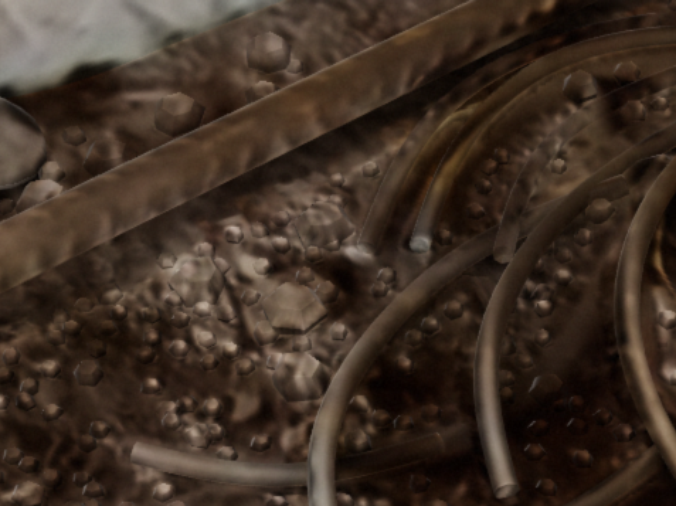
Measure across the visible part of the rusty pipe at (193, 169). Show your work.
True size: about 1.9 cm
Endpoints: (177, 137), (204, 192)
Size in the image = sqrt((204 - 177)^2 + (192 - 137)^2) = 61 px
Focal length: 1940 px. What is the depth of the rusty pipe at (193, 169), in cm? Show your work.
Depth = focal length * true size / size in the image = 1940 * 1.9 / 61 = 60.4 cm
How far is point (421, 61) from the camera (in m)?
0.64
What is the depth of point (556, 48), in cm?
66.8
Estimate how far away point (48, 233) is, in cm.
57.3
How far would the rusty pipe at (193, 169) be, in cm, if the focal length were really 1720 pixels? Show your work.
Depth = focal length * true size / size in the image = 1720 * 1.9 / 61 = 53.6 cm
